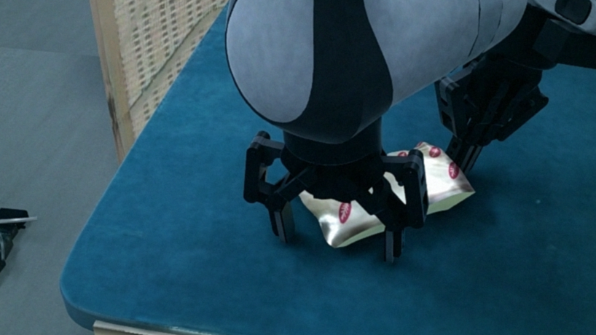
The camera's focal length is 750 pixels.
range to the spot at pixel (315, 290)	61 cm
the spot at pixel (398, 178) vs the spot at pixel (469, 217) closest	The spot at pixel (398, 178)
straight-line distance the spot at pixel (315, 290) to the spot at pixel (307, 274)	2 cm
distance camera to the spot at pixel (140, 92)	120 cm
